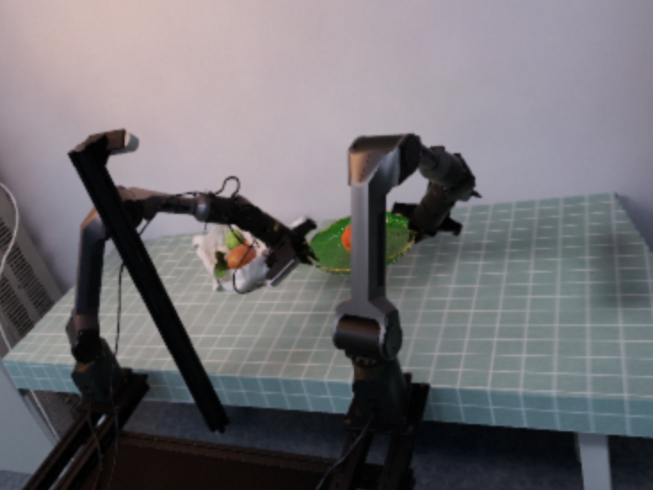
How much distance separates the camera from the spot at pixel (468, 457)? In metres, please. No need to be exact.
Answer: 1.9 metres
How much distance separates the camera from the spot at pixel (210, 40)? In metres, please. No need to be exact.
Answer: 1.5 metres
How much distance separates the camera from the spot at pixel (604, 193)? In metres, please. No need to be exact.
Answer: 1.5 metres
